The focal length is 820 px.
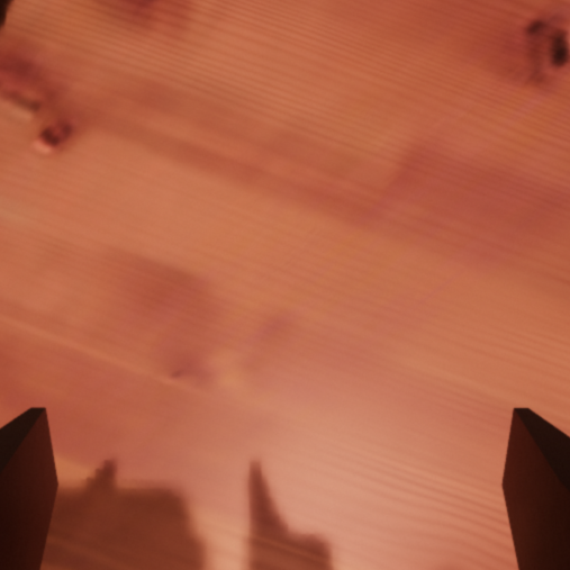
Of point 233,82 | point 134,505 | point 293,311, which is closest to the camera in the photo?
point 134,505

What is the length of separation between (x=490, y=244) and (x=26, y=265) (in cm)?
20.8

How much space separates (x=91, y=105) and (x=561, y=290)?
0.760 feet

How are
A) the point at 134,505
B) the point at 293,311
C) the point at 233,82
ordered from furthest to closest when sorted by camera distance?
1. the point at 233,82
2. the point at 293,311
3. the point at 134,505

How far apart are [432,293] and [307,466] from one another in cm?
9.5

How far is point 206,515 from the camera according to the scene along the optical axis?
0.338m

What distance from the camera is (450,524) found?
0.341 meters

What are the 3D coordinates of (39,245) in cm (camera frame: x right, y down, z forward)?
(-10.9, -1.7, 36.6)

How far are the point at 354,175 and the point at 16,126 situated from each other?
0.157m

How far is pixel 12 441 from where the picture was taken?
0.259ft

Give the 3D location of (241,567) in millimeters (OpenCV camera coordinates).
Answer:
(-18, 115, 333)

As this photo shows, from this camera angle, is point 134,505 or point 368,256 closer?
point 134,505

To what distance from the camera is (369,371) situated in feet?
1.171

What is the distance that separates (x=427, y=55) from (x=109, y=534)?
10.36 inches

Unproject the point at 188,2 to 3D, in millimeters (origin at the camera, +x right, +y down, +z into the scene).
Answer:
(-47, -136, 402)

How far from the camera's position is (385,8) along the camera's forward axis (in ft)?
1.331

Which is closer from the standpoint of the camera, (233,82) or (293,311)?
(293,311)

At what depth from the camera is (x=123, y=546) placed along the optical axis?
333 mm

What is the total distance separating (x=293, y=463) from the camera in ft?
1.132

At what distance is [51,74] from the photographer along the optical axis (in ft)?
1.274

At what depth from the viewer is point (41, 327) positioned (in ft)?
1.168

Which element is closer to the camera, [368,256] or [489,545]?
[489,545]

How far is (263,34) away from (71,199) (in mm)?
122
